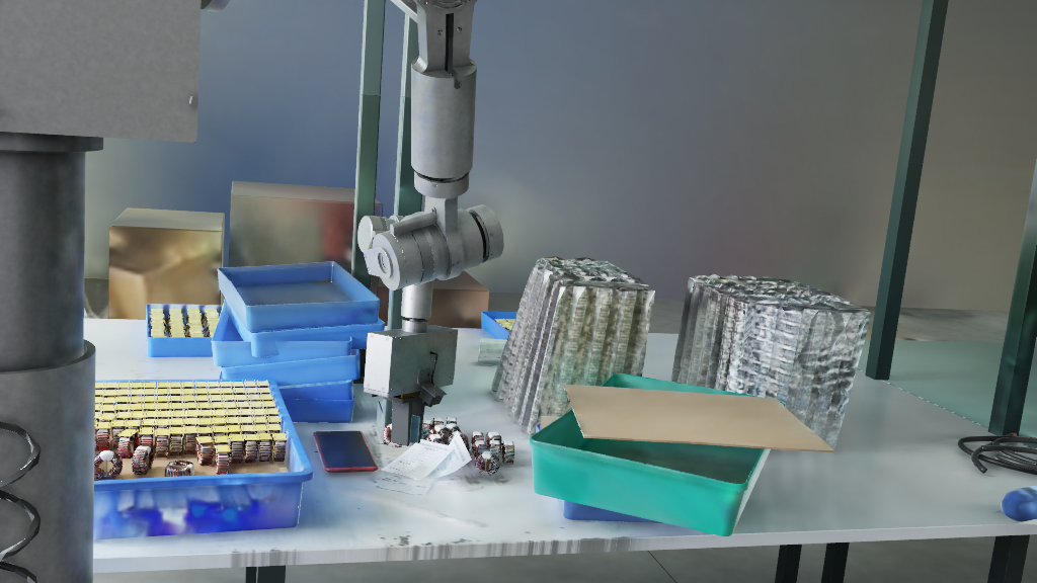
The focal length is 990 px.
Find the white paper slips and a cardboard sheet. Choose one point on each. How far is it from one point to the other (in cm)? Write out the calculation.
White paper slips: at (441, 457), depth ~ 149.6 cm
Cardboard sheet: at (639, 414), depth ~ 145.0 cm
Gap in the image plane ~ 30.2 cm
Depth gap = 149.6 - 145.0 = 4.6 cm
Distance = sqrt(gap in the image plane**2 + depth gap**2) = sqrt(30.2**2 + 4.6**2) = 30.5 cm
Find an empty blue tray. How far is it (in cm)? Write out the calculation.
Location: (260, 296)
Opposite edges: (226, 300), (371, 291)
Apparent span = sqrt((371 - 226)**2 + (300 - 291)**2) = 145 px
True span ~ 25.5 cm
Depth = focal length * true span / apparent span = 990 * 25.5 / 145 = 174.1 cm
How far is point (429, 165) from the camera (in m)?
1.039
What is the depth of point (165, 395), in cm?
150.7
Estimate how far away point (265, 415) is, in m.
1.484
